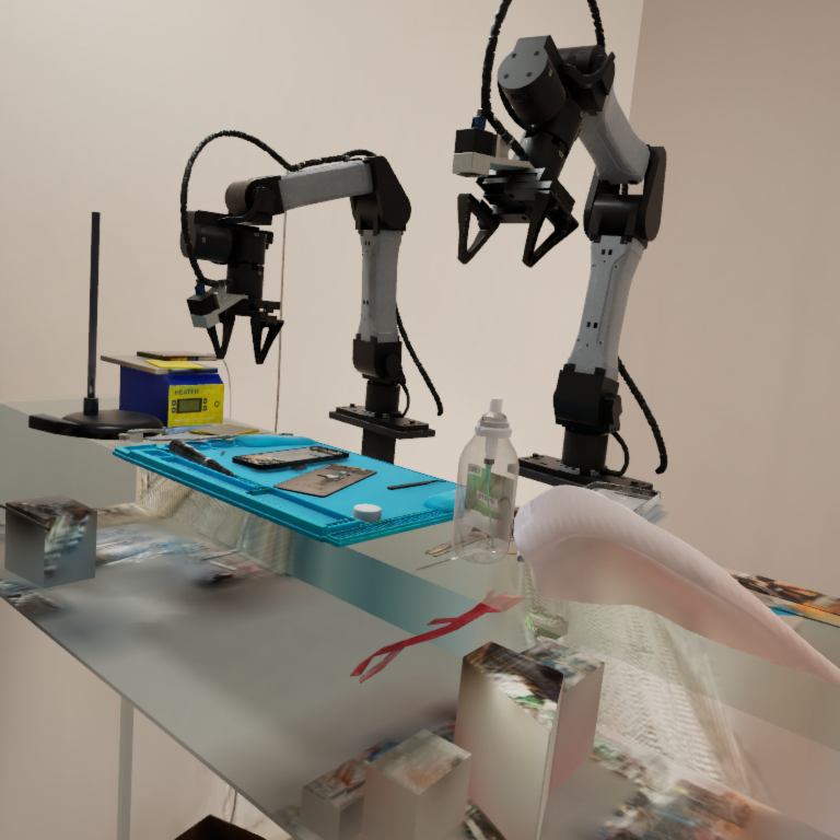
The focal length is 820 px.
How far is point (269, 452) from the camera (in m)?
1.164
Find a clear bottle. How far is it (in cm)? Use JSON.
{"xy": [485, 541], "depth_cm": 79.3}
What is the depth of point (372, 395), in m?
1.482
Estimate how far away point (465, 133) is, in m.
0.845
